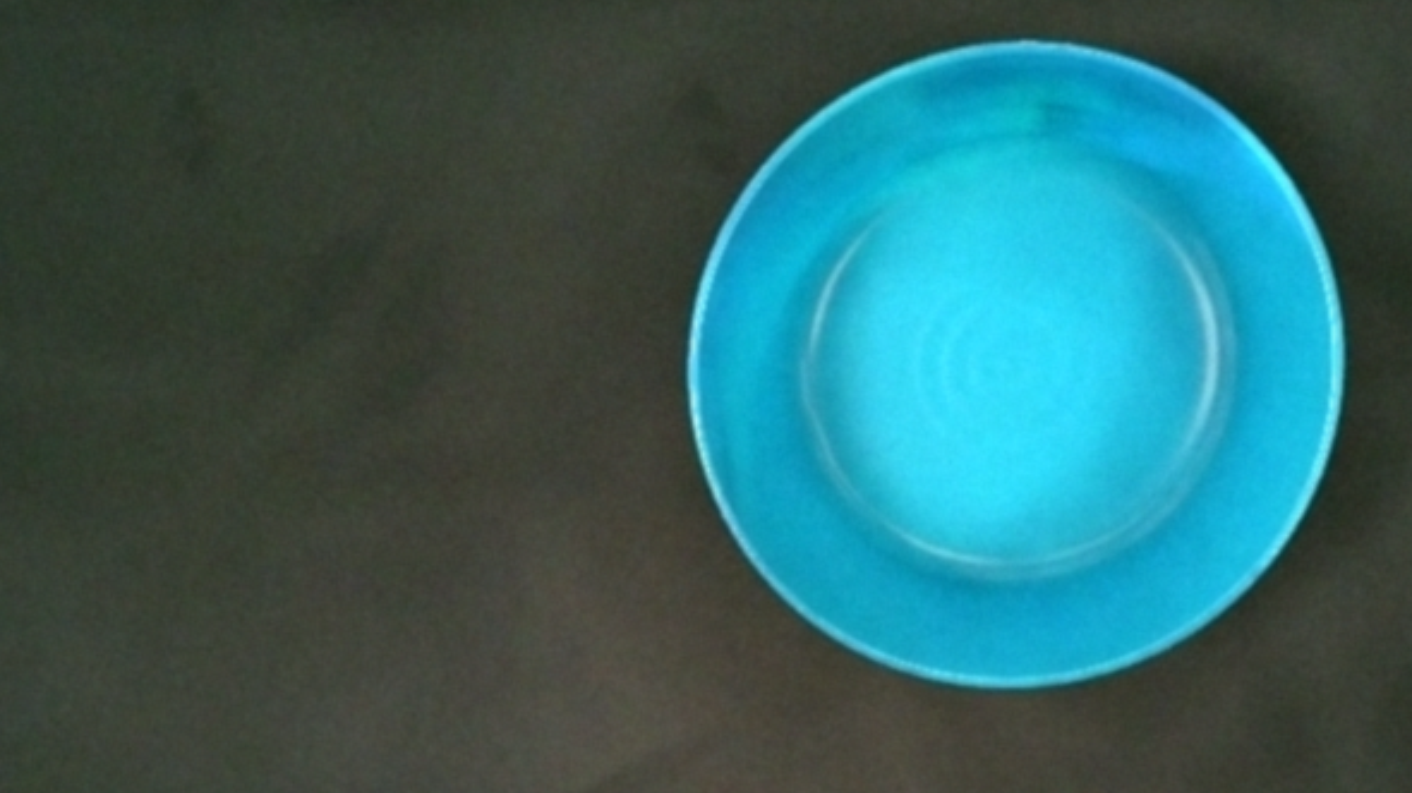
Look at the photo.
The width of the blue bowl is 12.0 centimetres.
The blue bowl has a depth from the camera of 31.0 centimetres.
